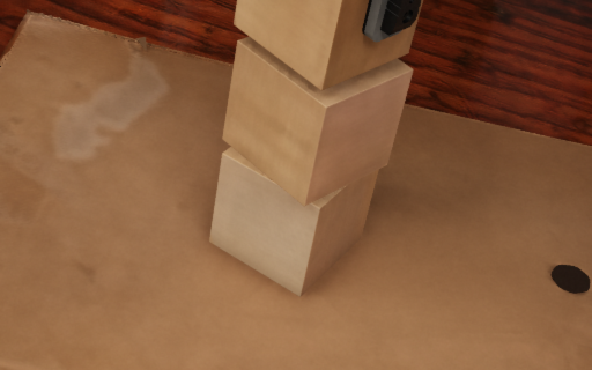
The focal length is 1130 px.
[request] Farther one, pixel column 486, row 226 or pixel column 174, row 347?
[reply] pixel column 486, row 226
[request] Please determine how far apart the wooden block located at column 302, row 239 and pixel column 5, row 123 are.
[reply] 19.8 centimeters
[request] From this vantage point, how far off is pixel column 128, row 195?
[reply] 60.8 centimeters
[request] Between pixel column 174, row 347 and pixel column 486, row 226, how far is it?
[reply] 20.4 centimeters
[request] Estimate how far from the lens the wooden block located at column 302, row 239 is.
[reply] 54.9 centimeters
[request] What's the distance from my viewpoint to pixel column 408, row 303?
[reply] 58.0 centimeters
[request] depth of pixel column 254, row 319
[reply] 55.4 centimeters
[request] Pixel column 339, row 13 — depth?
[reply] 46.6 centimeters
